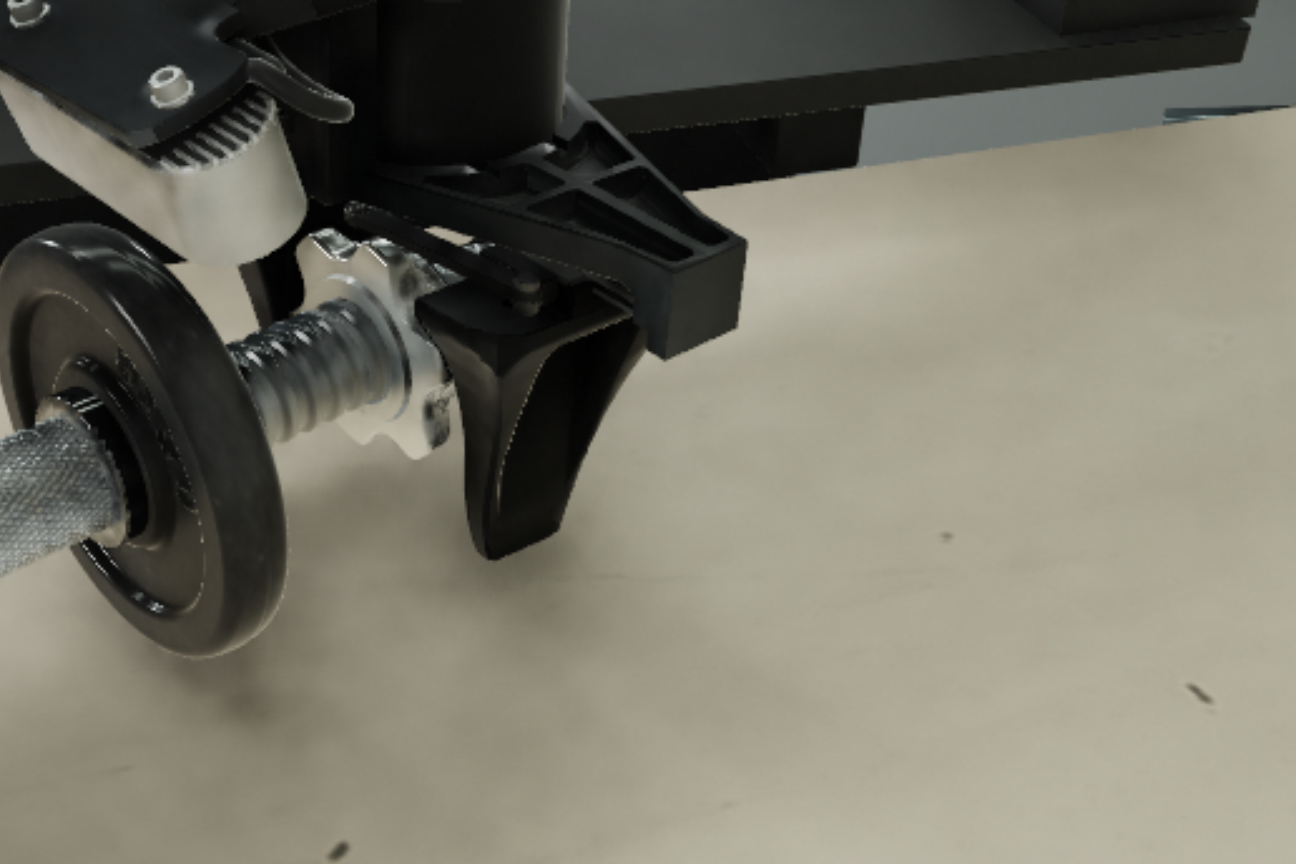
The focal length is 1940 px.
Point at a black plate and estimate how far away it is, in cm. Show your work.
Position in the image: (227, 561)
Endpoints: (45, 231), (243, 644)
Apparent span = sqrt((243 - 45)^2 + (644 - 231)^2) = 458 px
Real span: about 8.9 cm
Distance from the camera = focal length * real span / apparent span = 1940 * 8.9 / 458 = 37.7 cm
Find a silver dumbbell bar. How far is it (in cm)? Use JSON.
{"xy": [6, 516], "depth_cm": 37.1}
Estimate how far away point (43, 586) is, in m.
0.437
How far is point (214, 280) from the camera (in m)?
0.543
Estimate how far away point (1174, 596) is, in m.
0.441
